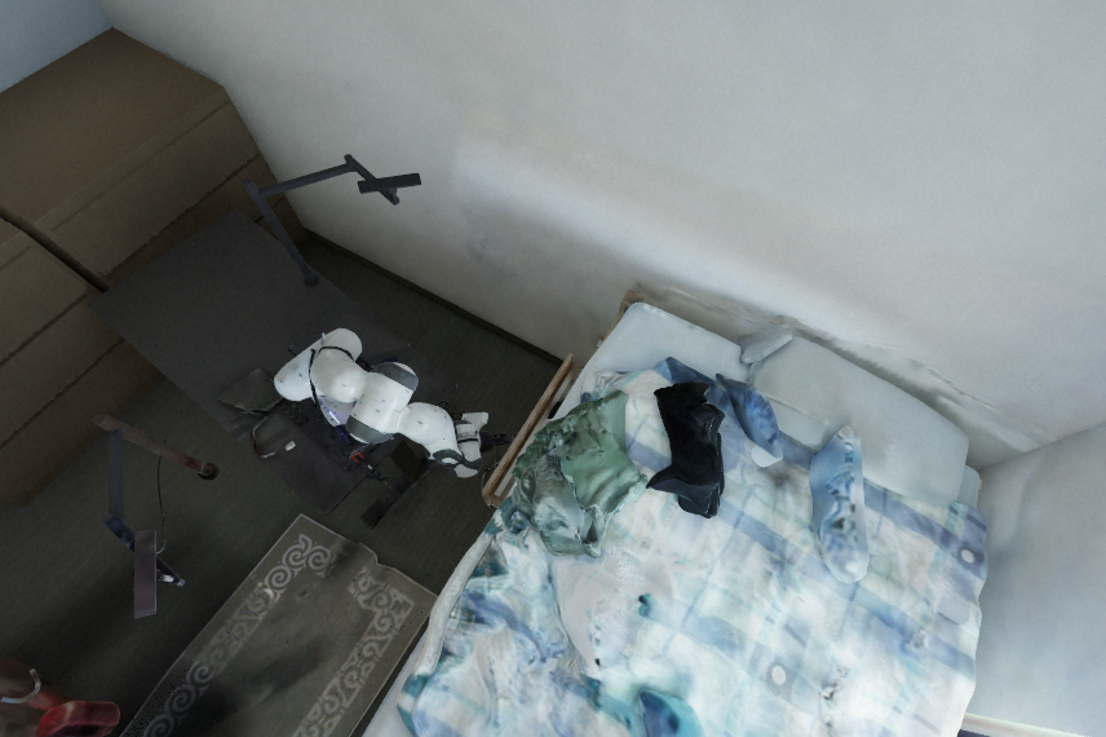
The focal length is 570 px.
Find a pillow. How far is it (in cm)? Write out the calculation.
Location: (804, 373)
Edges: (740, 355), (962, 476)
Span in the image = √((962 − 740)² + (476 − 355)²) = 253 px
Real span ≈ 76.0 cm
Distance from the camera = focal length × real span / span in the image = 570 × 76.0 / 253 = 171.2 cm
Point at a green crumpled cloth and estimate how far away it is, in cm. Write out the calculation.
Location: (579, 490)
Edges: (563, 417), (597, 558)
Span in the image = √((597 − 563)² + (558 − 417)²) = 145 px
Real span ≈ 38.2 cm
Distance from the camera = focal length × real span / span in the image = 570 × 38.2 / 145 = 150.2 cm
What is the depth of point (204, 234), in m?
2.199
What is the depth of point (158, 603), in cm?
223.3
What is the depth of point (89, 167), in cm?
194.7
